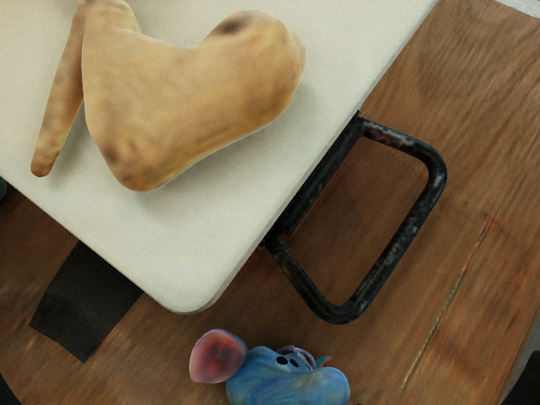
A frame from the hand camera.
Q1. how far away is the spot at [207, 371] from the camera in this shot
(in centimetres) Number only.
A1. 14.3

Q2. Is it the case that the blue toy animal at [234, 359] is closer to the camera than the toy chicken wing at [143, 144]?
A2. no

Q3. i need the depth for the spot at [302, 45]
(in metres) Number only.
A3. 0.078

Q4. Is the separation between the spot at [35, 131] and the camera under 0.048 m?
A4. no

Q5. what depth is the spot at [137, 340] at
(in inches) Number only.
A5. 6.6

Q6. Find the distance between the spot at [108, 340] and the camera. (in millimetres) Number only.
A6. 167

